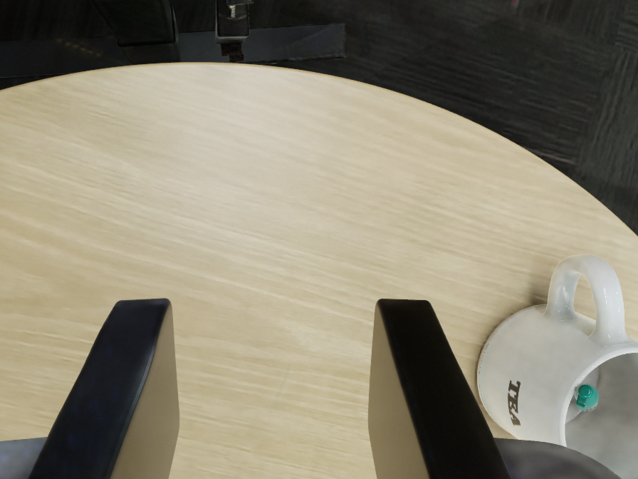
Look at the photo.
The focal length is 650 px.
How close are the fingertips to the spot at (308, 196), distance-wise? 0.35 m.
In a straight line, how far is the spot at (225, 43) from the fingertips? 0.40 m.
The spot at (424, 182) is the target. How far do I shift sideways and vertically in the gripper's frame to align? Right by 0.10 m; down by 0.08 m.
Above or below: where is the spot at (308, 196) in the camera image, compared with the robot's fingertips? Above.
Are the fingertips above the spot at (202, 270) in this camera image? No.
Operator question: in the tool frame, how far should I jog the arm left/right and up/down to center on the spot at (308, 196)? Right by 0.02 m; down by 0.09 m.
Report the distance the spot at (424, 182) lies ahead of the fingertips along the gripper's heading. 0.35 m.
